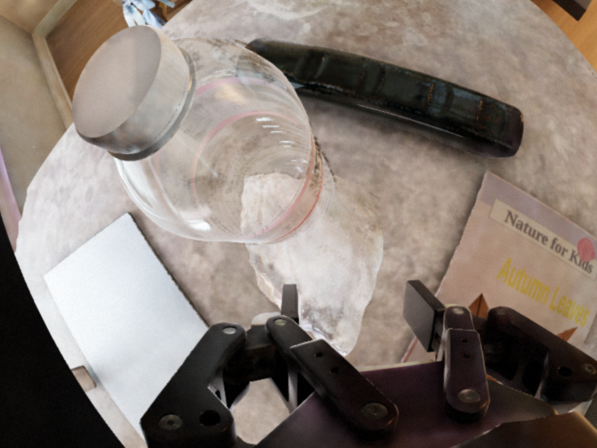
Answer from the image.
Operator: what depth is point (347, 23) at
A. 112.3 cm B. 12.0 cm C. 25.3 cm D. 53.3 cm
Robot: C
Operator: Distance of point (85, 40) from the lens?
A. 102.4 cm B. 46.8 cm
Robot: A
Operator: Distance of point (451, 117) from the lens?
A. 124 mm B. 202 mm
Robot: B
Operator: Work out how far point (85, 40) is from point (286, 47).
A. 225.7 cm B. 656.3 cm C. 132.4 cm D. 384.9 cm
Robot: C
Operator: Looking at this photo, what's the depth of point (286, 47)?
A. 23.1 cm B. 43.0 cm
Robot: A
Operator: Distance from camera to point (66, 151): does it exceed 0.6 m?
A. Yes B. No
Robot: B
